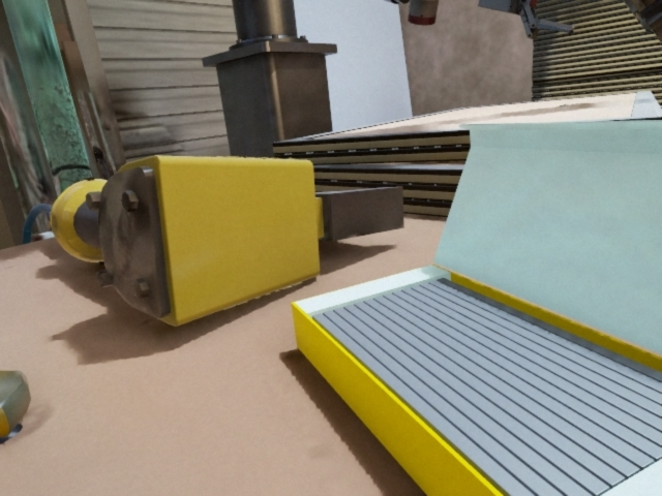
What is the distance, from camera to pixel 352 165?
402mm

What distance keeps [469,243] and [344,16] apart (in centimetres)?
176.4

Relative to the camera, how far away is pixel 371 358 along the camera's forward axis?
0.128 metres

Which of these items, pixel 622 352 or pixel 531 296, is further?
pixel 531 296

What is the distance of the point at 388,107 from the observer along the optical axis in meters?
1.918

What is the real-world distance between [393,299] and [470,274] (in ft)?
0.104

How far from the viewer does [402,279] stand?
7.08 inches

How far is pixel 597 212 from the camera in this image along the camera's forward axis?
0.135m

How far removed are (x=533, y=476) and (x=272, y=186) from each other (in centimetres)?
16.1

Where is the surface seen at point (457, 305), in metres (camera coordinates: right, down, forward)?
(0.042, 0.019, 0.155)

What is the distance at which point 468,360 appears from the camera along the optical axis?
0.122 meters

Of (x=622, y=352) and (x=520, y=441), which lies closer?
(x=520, y=441)

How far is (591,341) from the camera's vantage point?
5.11 inches

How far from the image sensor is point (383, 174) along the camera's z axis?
368mm

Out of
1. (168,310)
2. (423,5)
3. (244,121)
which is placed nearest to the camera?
(168,310)

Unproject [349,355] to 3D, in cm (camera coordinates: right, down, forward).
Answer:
(0.5, 3.0, 13.0)

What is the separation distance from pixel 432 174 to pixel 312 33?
1.463 m
